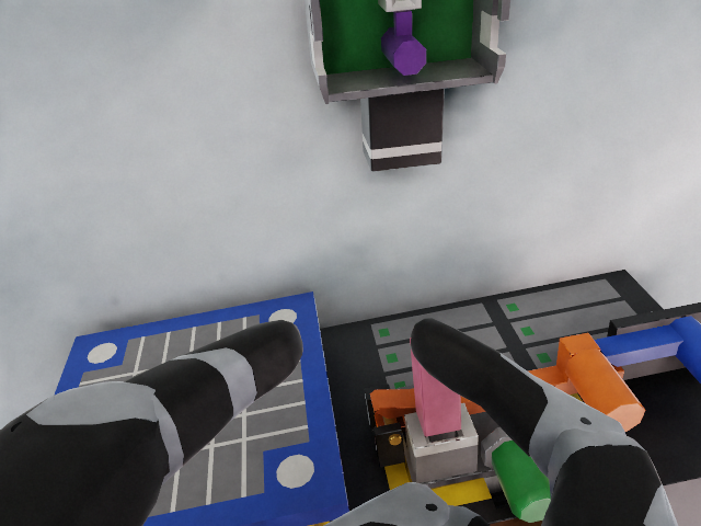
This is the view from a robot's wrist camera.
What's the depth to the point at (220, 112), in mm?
Approx. 233 millimetres
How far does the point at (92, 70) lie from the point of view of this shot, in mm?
Approx. 217 millimetres
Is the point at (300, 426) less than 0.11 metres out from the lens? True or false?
False
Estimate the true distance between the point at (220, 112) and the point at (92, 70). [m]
Approx. 0.049 metres
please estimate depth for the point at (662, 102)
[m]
Approx. 0.260 metres
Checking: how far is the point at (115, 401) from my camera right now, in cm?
Approx. 8.9 centimetres
